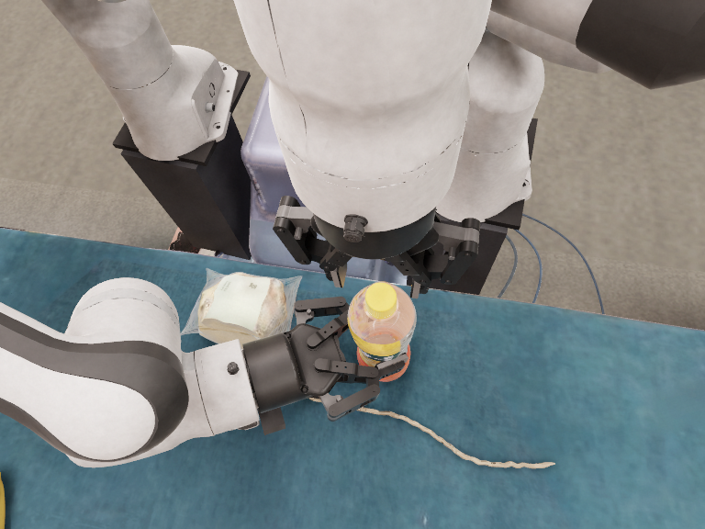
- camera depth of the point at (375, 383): 519 mm
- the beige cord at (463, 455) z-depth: 576 mm
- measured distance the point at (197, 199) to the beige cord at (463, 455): 626 mm
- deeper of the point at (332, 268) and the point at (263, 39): the point at (332, 268)
